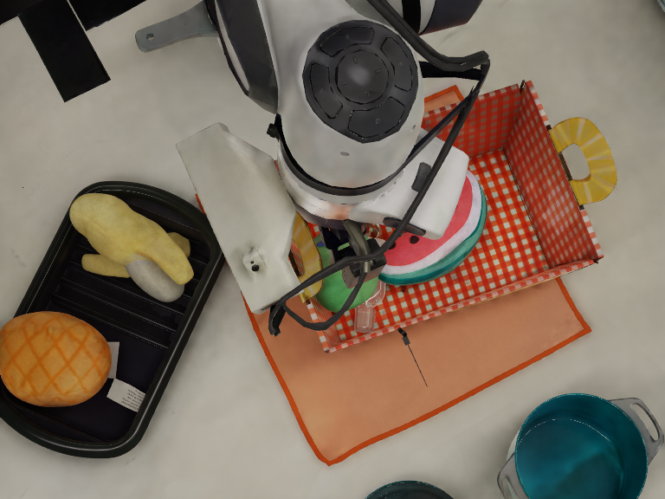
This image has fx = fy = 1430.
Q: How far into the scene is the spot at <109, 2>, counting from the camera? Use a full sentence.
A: From where the picture was taken, the spot at <109, 2> is about 1.42 meters away.
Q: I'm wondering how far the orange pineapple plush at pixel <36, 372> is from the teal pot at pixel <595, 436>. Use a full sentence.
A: The distance of the teal pot at pixel <595, 436> from the orange pineapple plush at pixel <36, 372> is about 0.50 meters.
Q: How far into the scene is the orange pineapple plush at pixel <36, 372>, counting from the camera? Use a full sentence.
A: The estimated depth of the orange pineapple plush at pixel <36, 372> from the camera is 1.23 meters.
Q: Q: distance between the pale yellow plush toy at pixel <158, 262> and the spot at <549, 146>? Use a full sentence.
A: Going straight from the pale yellow plush toy at pixel <158, 262> to the spot at <549, 146> covers 0.36 meters.
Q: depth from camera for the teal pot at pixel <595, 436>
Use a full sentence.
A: The teal pot at pixel <595, 436> sits 1.30 meters from the camera.
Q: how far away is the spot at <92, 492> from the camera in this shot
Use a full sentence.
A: In this image, the depth of the spot at <92, 492> is roughly 1.28 meters.
